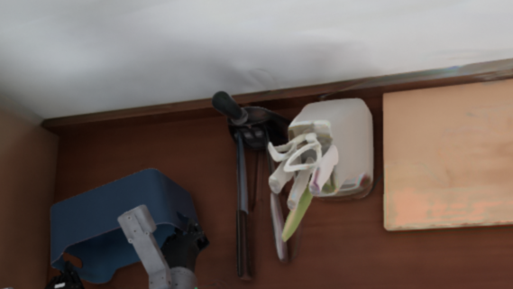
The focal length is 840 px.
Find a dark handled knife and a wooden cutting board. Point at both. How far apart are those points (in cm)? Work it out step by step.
Dark handled knife: at (243, 234), depth ≈ 145.4 cm
Wooden cutting board: at (479, 130), depth ≈ 136.7 cm
Offset across the image ≈ 42.3 cm
Depth offset = 145.4 - 136.7 = 8.7 cm
Distance = sqrt(offset across the image^2 + depth offset^2) = sqrt(42.3^2 + 8.7^2) = 43.2 cm
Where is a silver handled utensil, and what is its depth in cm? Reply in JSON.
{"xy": [278, 215], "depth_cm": 143.6}
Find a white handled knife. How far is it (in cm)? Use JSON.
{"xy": [325, 172], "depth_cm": 119.0}
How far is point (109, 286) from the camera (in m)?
1.570
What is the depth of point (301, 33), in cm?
127.6
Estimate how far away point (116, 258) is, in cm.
157.4
